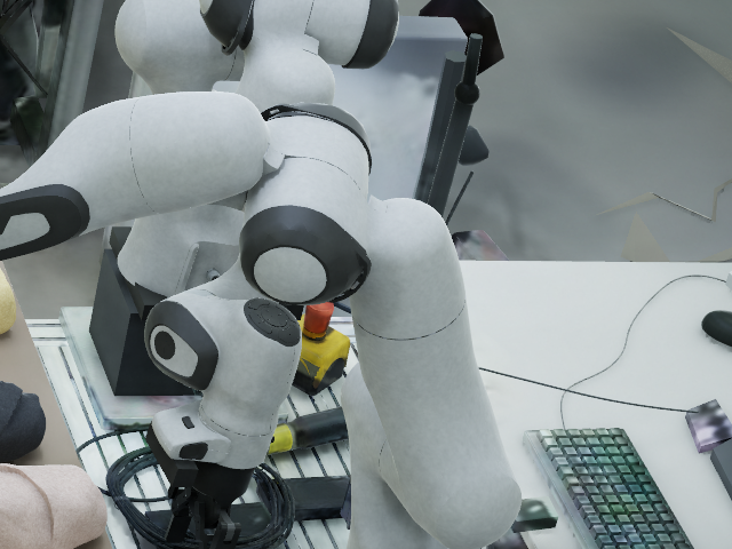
What's the distance to point (522, 341) from the camera position (m)?
4.33 m.
How far is point (39, 485) from the keyboard @ (623, 487) (m)?
0.82 m.
Is point (264, 261) farther from the camera than point (39, 485)?
No.
depth from camera for point (63, 233)
[m]
3.07 m.
What depth does the camera see the keyboard @ (623, 487) at (m)?
4.05 m.
Guess how far point (395, 97) is from the lens. [m]
5.62 m.
How far do you reckon point (395, 97) is from point (522, 341) (m)?
1.35 m.
